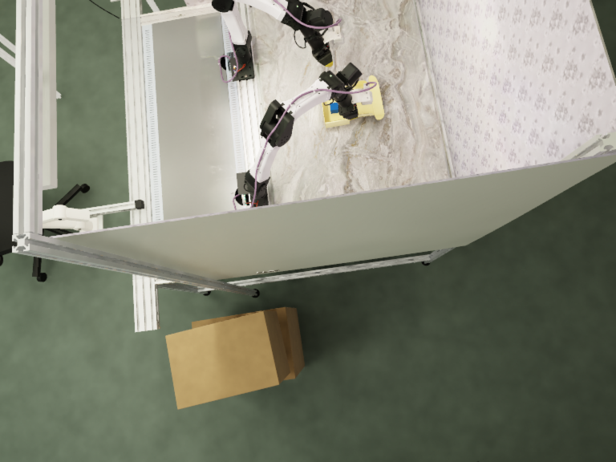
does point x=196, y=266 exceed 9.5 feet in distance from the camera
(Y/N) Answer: N.
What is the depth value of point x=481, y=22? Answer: 4.0 feet.
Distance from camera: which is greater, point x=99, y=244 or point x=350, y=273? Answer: Point x=350, y=273.
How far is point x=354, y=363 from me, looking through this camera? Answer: 7.5 feet.
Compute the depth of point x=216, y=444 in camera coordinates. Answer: 7.4 feet.
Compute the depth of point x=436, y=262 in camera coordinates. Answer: 7.7 feet.
